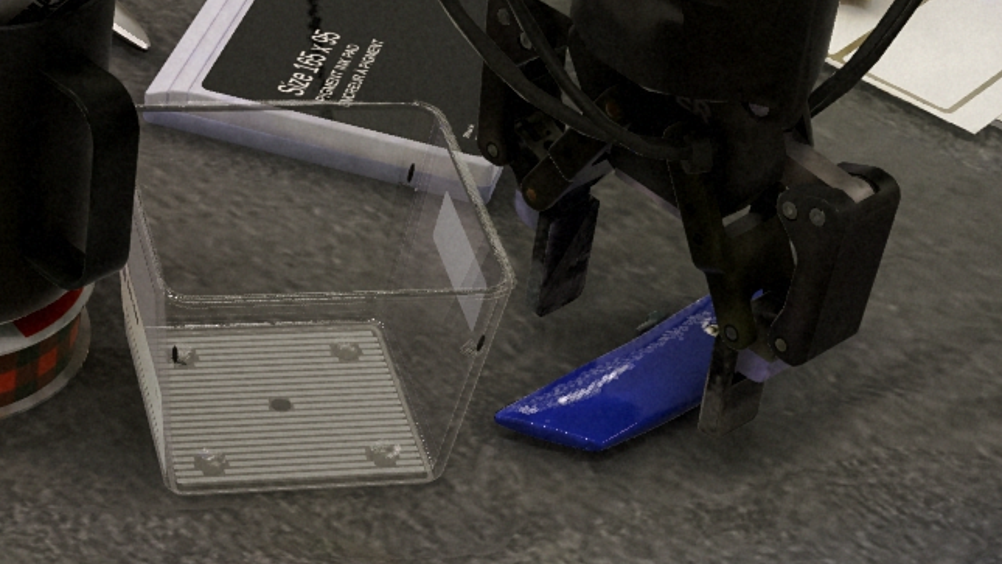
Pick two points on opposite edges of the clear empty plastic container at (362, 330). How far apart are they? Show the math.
Real size ≈ 11.8 cm
Opposite edges: (123, 301), (517, 283)
Apparent size = √((517 − 123)² + (301 − 283)²) = 394 px
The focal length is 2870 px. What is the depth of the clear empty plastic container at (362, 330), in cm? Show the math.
Depth = focal length × real size ÷ apparent size = 2870 × 11.8 ÷ 394 = 86.0 cm
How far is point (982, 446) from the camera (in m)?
0.908
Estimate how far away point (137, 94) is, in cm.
99.2
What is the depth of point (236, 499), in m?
0.825
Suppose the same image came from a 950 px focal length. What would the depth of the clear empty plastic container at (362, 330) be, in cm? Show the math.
Depth = focal length × real size ÷ apparent size = 950 × 11.8 ÷ 394 = 28.5 cm
